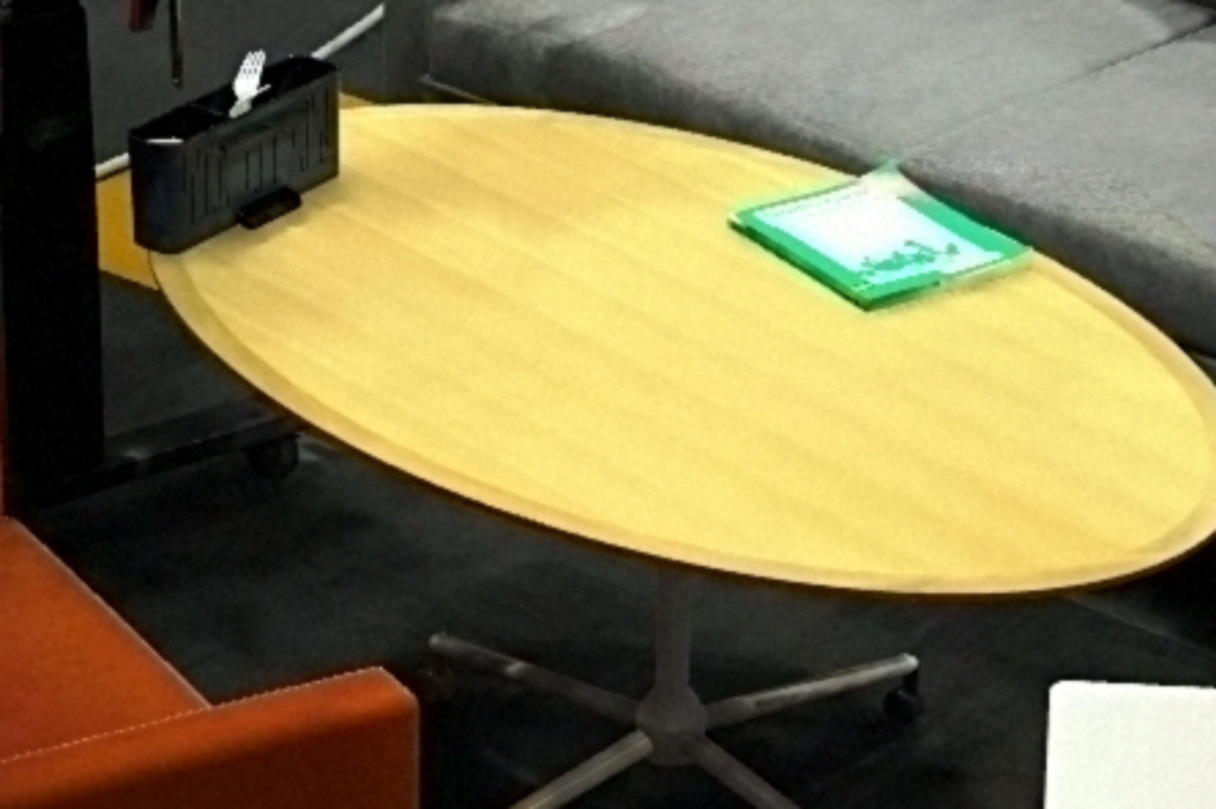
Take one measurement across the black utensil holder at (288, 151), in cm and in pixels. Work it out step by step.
Real size ≈ 13.7 cm
Edge pixels: (209, 93), (268, 224)
Size in pixels = √((268 − 209)² + (224 − 93)²) = 144 px
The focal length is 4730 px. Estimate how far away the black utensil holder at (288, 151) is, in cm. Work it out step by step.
Depth = focal length × real size ÷ size in pixels = 4730 × 13.7 ÷ 144 = 450.0 cm
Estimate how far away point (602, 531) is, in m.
3.97
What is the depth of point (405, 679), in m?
4.84
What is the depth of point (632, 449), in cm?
410.9
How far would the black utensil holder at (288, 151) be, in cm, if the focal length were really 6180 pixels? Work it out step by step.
Depth = focal length × real size ÷ size in pixels = 6180 × 13.7 ÷ 144 = 588.0 cm
